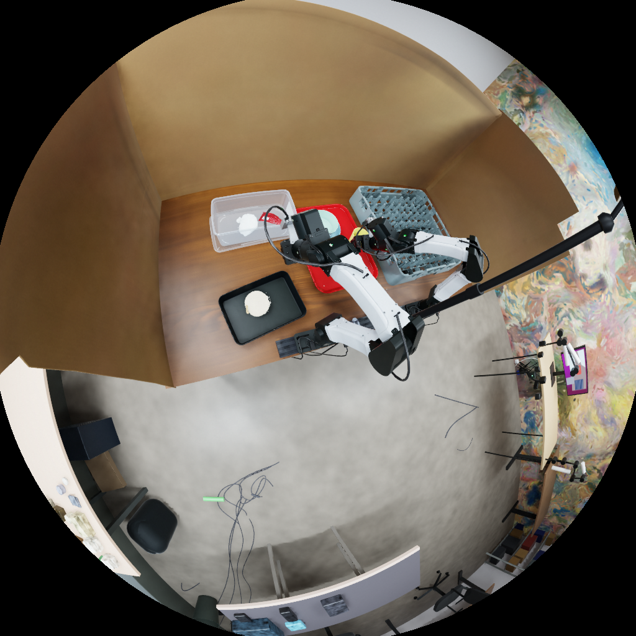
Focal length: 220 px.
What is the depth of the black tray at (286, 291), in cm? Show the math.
Real size ≈ 27.3 cm
Edge pixels: (226, 322), (296, 290)
Apparent size = √((296 − 226)² + (322 − 290)²) = 77 px
Depth = focal length × real size ÷ apparent size = 220 × 27.3 ÷ 77 = 78.0 cm
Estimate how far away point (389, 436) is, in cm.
159.1
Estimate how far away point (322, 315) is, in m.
0.840
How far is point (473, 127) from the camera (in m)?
0.673
